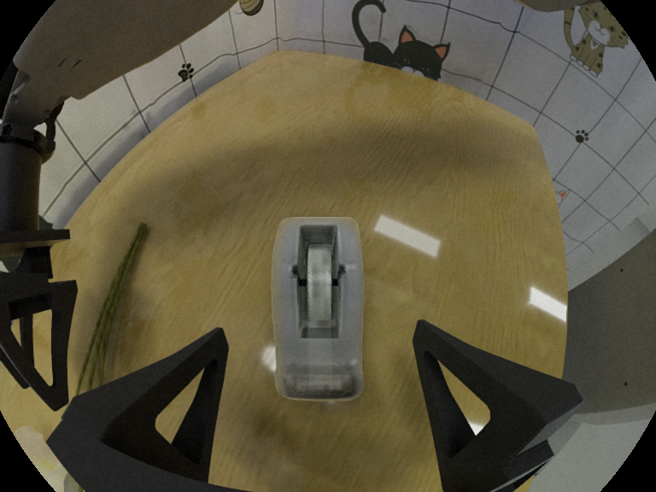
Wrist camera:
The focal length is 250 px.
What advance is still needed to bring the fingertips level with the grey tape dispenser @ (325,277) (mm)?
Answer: Still 25 mm.
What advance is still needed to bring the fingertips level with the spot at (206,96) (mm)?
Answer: Still 348 mm.
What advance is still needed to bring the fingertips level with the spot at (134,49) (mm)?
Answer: Still 38 mm.
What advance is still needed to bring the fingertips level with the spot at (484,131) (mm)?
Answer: Still 270 mm.
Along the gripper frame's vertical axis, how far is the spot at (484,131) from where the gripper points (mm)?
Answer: The gripper should go 120 mm up.
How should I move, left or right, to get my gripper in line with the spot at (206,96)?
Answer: left
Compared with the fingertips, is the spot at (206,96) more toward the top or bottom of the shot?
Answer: The spot at (206,96) is nearer the top of the shot than the fingertips.
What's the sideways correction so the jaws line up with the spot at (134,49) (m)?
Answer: Something like 0.103 m to the left.
